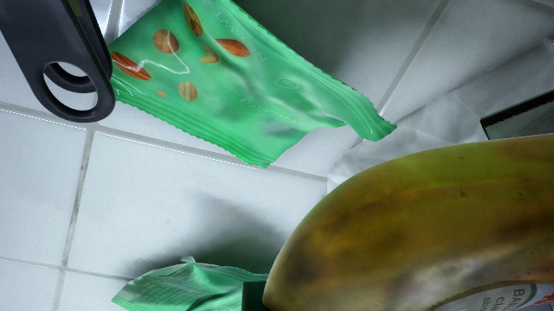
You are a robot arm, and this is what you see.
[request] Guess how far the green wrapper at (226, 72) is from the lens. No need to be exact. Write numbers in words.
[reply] Twenty-three centimetres
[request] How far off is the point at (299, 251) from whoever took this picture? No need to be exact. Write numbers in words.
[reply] Thirteen centimetres
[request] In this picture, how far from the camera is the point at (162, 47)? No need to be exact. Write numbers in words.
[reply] Twenty-three centimetres
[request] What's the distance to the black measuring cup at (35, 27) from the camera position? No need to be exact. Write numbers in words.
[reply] Sixteen centimetres
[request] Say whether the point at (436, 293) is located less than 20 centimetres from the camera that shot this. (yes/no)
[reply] Yes
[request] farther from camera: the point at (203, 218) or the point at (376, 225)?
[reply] The point at (203, 218)
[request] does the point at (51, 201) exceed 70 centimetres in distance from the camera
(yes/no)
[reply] No
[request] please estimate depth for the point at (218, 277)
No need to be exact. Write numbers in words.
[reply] Thirty centimetres
